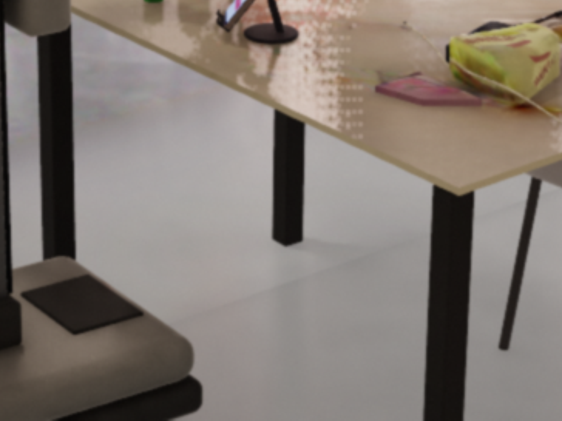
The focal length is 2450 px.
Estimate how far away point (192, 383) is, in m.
4.480
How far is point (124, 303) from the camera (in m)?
4.560
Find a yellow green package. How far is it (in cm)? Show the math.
Pixel: (538, 62)
Edge pixels: (449, 63), (558, 63)
Size in pixels = 558 - 449 = 109 px
Physical size ≈ 18.6 cm
Distance from the camera = focal length · physical size / size in pixels = 2450 · 18.6 / 109 = 418.1 cm
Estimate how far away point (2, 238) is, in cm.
434.0
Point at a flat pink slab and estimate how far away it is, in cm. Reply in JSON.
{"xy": [445, 94], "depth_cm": 407.5}
